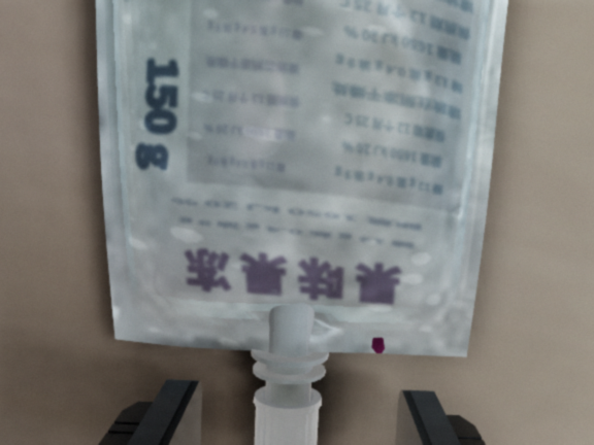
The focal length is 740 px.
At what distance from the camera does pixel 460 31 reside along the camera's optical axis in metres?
0.14

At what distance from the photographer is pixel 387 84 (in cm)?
13.8

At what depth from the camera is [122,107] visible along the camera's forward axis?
15.1cm

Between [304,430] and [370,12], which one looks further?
[304,430]

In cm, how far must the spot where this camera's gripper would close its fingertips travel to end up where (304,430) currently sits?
0.8

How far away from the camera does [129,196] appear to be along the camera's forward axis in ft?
0.51

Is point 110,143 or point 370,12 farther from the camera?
point 110,143

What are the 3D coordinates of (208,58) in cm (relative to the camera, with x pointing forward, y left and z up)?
(13.6, 1.6, 3.0)

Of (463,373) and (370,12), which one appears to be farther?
(463,373)

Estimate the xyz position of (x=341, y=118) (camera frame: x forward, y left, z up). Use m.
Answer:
(0.138, -0.008, 0.019)

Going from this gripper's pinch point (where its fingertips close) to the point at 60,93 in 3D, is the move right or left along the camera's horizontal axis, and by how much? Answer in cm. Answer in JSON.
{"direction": "left", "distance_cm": 5.2}

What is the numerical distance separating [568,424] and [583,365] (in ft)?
0.05

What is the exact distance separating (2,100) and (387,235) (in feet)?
0.29

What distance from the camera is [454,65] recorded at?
0.14 m

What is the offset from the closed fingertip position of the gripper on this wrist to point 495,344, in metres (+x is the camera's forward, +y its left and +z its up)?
(0.018, -0.046, 0.016)

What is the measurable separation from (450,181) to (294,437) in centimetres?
6.3

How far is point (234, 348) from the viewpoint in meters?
0.16

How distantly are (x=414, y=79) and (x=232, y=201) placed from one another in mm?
42

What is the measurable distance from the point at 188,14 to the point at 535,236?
89 mm

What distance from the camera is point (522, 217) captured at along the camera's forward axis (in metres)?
0.16

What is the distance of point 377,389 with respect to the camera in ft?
0.56

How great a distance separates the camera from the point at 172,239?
0.493ft

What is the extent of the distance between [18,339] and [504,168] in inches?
4.60

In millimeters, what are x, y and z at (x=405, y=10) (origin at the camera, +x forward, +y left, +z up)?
(135, -20, 39)
